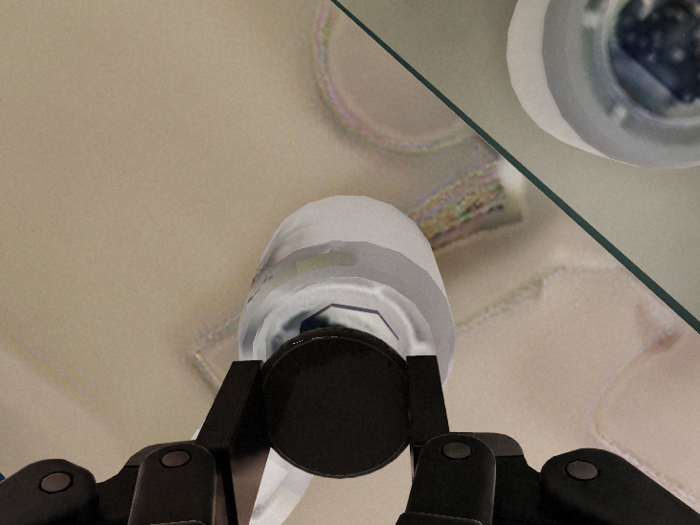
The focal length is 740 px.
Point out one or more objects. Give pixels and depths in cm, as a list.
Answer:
- round cover [340, 381]: 16.0 cm

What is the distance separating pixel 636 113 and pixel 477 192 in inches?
2.70

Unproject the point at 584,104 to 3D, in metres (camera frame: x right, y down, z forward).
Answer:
(0.051, -0.034, 0.160)

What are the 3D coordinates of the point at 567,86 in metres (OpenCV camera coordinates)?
(0.047, -0.038, 0.160)

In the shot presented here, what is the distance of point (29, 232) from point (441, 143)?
134 millimetres

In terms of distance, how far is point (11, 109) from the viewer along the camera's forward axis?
225 mm

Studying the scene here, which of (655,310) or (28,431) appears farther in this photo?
(28,431)

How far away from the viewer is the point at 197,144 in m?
0.226

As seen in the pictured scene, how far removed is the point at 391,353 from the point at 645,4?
0.093m

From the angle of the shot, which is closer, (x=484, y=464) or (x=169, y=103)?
(x=484, y=464)

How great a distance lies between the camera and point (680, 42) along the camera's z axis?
0.529 feet

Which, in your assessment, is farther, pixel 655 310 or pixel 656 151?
pixel 655 310

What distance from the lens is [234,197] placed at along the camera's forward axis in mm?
230

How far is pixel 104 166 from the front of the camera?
0.229m

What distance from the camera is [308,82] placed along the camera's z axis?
0.715 feet

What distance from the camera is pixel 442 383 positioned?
0.641 ft

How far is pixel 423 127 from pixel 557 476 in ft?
0.435

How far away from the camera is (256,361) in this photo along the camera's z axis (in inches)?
6.38
